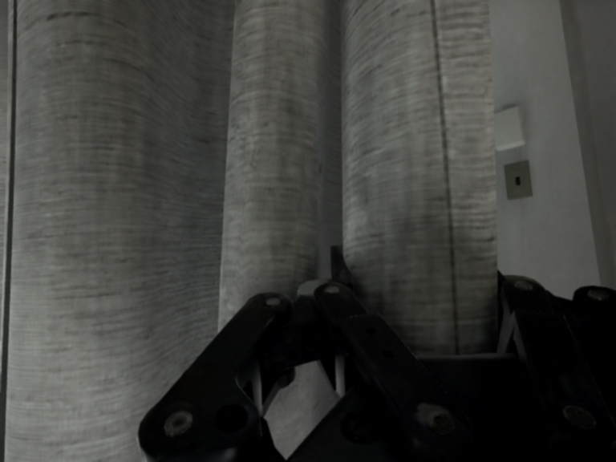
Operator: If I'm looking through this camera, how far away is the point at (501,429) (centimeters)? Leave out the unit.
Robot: 7.7
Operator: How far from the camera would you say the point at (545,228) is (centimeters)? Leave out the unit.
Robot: 114.4
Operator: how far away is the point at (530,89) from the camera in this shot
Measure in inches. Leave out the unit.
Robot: 47.2
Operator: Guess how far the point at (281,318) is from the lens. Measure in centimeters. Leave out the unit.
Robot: 11.6
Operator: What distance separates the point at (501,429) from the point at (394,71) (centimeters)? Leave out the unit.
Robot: 10.7
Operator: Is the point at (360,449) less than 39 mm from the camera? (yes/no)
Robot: No.
